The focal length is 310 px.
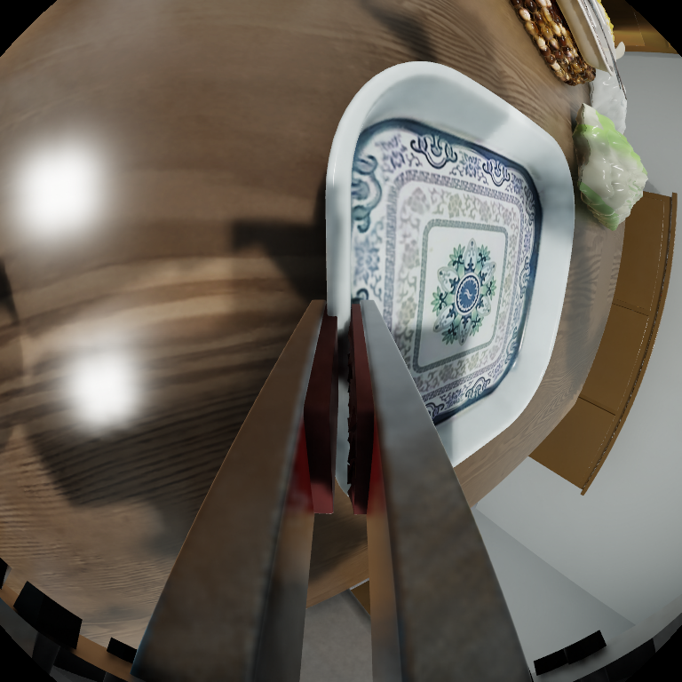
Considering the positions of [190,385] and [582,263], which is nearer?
[190,385]

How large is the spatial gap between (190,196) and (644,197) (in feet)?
5.646

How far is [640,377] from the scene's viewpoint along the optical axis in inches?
38.69

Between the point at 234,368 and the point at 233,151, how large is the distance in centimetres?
7.0

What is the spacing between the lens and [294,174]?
0.086 m

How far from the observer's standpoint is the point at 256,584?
0.57 inches

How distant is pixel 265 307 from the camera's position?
0.319ft

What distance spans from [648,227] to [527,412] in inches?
57.35

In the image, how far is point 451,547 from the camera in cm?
1.7

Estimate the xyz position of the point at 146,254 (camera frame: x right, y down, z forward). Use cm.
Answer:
(-5.5, -2.4, 7.2)

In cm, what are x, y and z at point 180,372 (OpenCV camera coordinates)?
(-5.1, 1.0, 8.8)

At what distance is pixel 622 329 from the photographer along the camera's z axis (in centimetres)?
105.2

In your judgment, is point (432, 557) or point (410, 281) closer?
point (432, 557)

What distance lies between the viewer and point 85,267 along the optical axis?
0.063 m

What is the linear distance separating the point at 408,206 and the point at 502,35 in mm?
175

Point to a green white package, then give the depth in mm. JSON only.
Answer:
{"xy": [605, 170], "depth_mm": 164}

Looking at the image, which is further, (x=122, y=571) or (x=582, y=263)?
(x=582, y=263)

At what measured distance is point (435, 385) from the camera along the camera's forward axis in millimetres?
126
